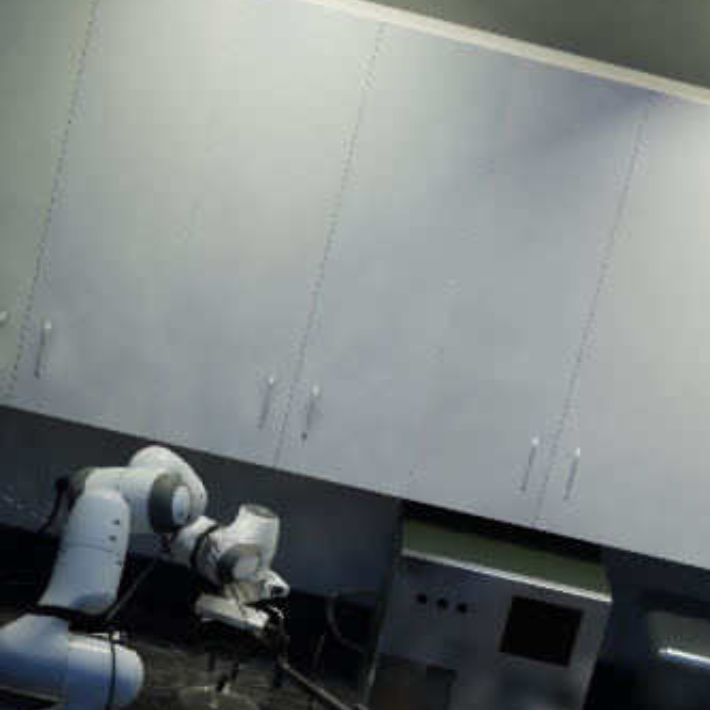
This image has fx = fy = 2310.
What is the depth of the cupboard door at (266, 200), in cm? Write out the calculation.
Real size ≈ 91.0 cm
Edges: (206, 451), (314, 2)
Size in the image = sqrt((314 - 206)^2 + (451 - 2)^2) = 462 px
Distance = focal length * real size / size in the image = 2310 * 91.0 / 462 = 455.0 cm
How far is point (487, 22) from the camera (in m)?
4.73
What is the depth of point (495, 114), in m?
4.46
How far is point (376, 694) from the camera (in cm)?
453.6
